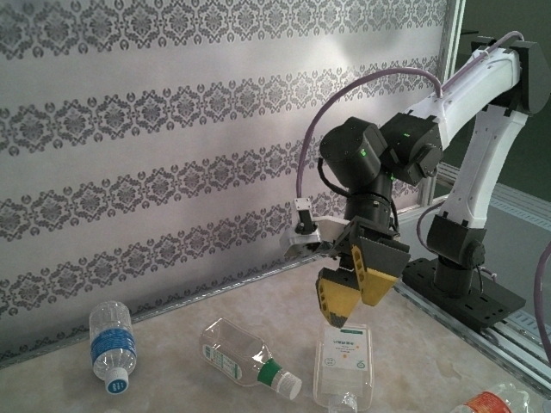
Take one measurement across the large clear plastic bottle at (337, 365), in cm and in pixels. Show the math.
True span ≈ 8.0 cm
Edge pixels: (315, 364), (373, 368)
Span in pixels = √((373 - 315)² + (368 - 364)²) = 58 px
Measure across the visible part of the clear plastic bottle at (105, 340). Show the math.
True span ≈ 6.1 cm
Edge pixels: (90, 342), (133, 337)
Span in pixels = √((133 - 90)² + (342 - 337)²) = 43 px
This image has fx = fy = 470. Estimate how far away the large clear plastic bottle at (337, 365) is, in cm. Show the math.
Distance from the camera = focal length × true span / span in pixels = 470 × 8.0 / 58 = 64.8 cm
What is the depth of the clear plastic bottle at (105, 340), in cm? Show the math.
Distance from the camera = focal length × true span / span in pixels = 470 × 6.1 / 43 = 66.7 cm
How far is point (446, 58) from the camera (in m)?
1.055
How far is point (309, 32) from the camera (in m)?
0.873
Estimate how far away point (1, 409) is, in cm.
65.3
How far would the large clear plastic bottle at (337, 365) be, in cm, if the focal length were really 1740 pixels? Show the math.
Distance from the camera = focal length × true span / span in pixels = 1740 × 8.0 / 58 = 240.0 cm
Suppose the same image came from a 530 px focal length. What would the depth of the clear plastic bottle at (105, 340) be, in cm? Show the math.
Distance from the camera = focal length × true span / span in pixels = 530 × 6.1 / 43 = 75.2 cm
